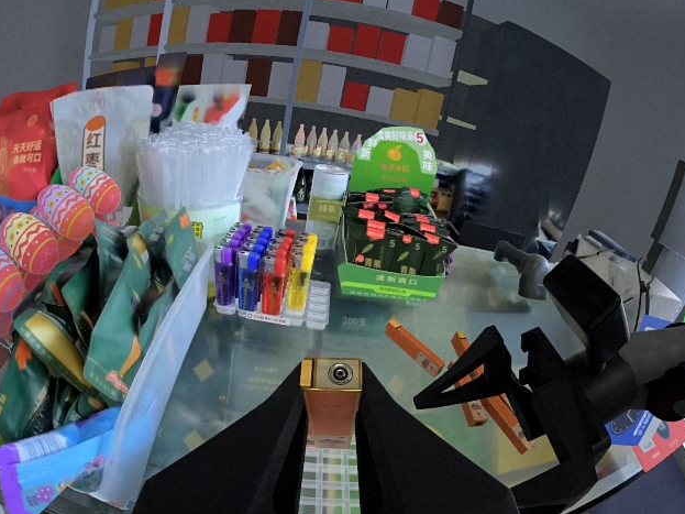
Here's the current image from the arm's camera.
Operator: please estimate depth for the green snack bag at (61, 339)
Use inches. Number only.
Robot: 5.5
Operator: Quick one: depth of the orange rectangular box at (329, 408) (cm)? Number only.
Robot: 9.4
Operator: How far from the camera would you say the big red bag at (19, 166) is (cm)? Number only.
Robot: 27.4
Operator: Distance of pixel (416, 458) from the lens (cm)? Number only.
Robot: 4.9
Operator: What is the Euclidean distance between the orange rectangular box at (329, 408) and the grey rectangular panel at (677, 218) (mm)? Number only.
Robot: 962
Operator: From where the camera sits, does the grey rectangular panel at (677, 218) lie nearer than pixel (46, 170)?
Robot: no
